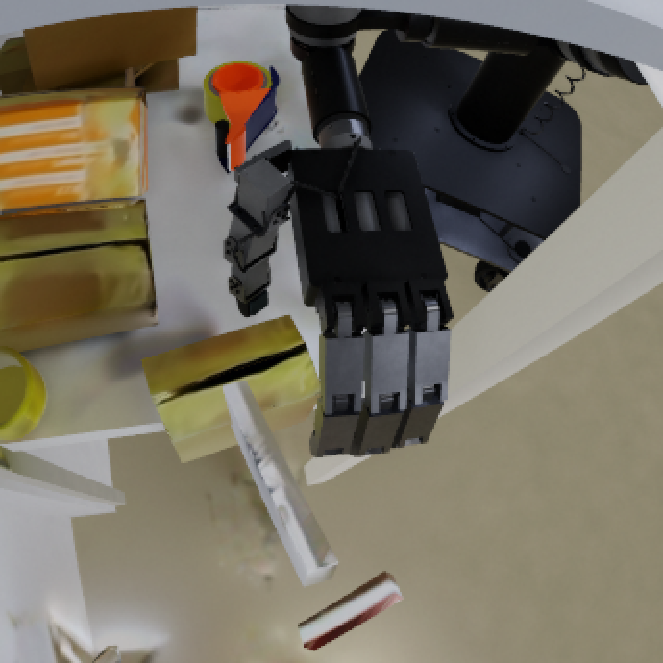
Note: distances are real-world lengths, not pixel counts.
straight-line distance the spot at (24, 343) to the spot at (371, 68): 109.6 cm.
closer: the spot at (8, 352) or the spot at (540, 168): The spot at (8, 352).
the spot at (371, 68) depth from viewpoint: 124.7 cm.
Distance (the spot at (540, 168), the spot at (8, 352)): 122.5 cm.
camera range to the spot at (331, 225): 37.7 cm.
lens-to-spot at (24, 343) distance: 50.7 cm.
estimated 3D distance, the spot at (331, 225) to the spot at (14, 318): 33.4 cm.
